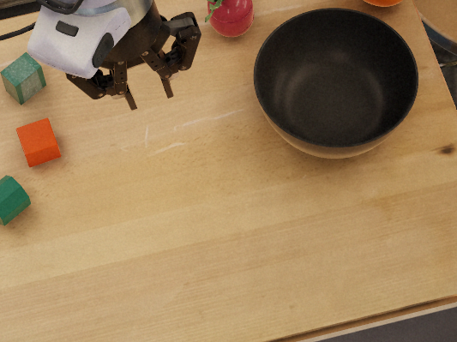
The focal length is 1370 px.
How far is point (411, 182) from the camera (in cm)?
142.8
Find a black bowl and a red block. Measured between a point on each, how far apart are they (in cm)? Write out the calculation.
Black bowl: pixel (332, 112), depth ≈ 146.9 cm
Red block: pixel (46, 151), depth ≈ 144.2 cm
Difference across the image ≈ 30.5 cm
Depth difference = 146.9 − 144.2 = 2.7 cm
Distance = √(difference across the image² + depth difference²) = √(30.5² + 2.7²) = 30.6 cm
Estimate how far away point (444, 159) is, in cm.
143.9
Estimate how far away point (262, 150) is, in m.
1.46
